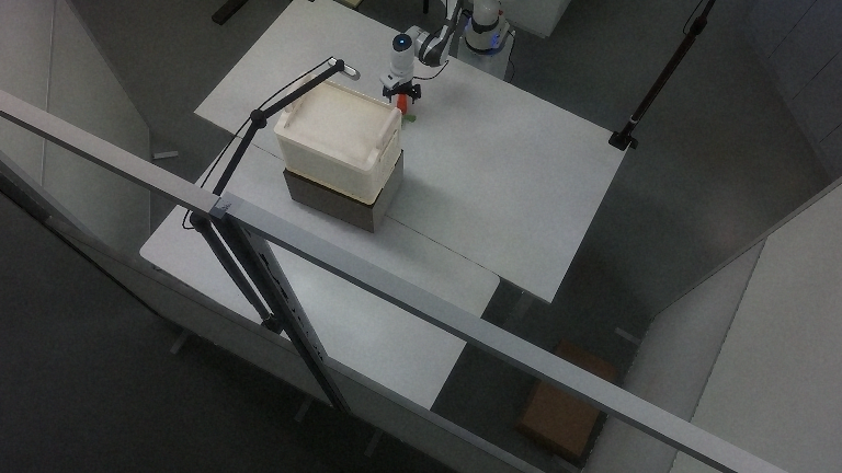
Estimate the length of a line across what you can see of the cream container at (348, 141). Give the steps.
Real size: about 41.7 cm
Opposite edges: (281, 113), (396, 162)
Size in the image = sqrt((396 - 281)^2 + (162 - 113)^2) = 125 px
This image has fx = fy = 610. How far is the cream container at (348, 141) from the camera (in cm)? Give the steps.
Depth = focal length * real size / size in the image = 610 * 41.7 / 125 = 203.5 cm
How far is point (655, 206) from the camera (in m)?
3.233
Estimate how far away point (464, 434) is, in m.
1.698
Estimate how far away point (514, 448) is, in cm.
270.9
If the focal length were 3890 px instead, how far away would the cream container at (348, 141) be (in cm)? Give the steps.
Depth = focal length * real size / size in the image = 3890 * 41.7 / 125 = 1297.7 cm
